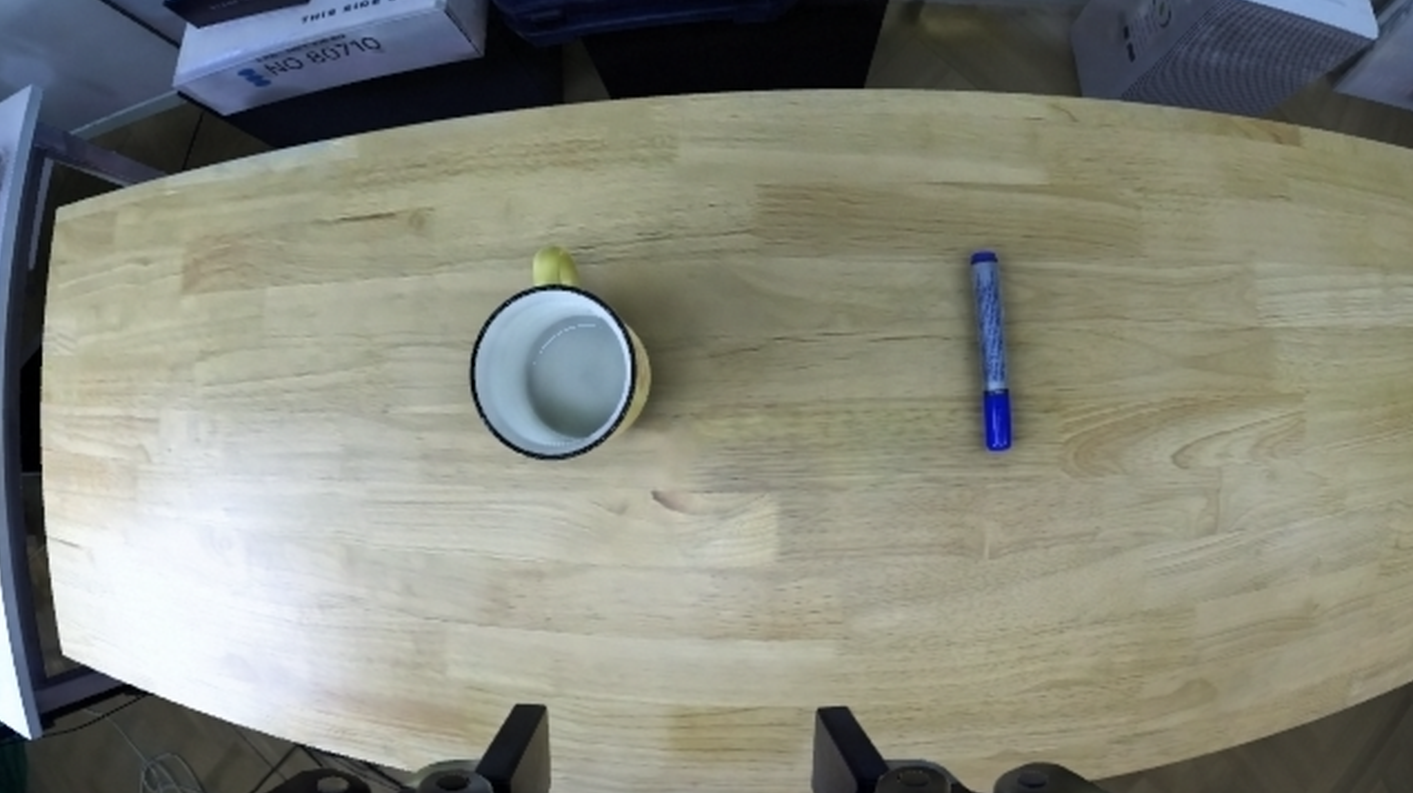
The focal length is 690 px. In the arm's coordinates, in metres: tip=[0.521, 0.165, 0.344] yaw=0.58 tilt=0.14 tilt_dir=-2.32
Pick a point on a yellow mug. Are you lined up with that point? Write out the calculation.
Yellow mug: pixel (578, 372)
Spot straight below the gripper: (738, 518)
Error right in the image: about -0.103 m
Error up in the image: about 0.095 m
Image right, in the arm's axes = (cos(yaw), sin(yaw)) = (cos(0.58), sin(0.58)) = (0.836, 0.548)
Image up, in the arm's axes = (-sin(yaw), cos(yaw)) = (-0.548, 0.836)
Move = error right * image right + error up * image up = -0.103 * (0.836, 0.548) + 0.095 * (-0.548, 0.836) = (-0.138, 0.023) m
Target = tip + move = (0.521, 0.165) + (-0.138, 0.023) = (0.383, 0.188) m
Distance to move = sqrt((-0.138)^2 + 0.023^2) = 0.140 m
Lined up (within 0.02 m)? 0.140 >= 0.02, so no
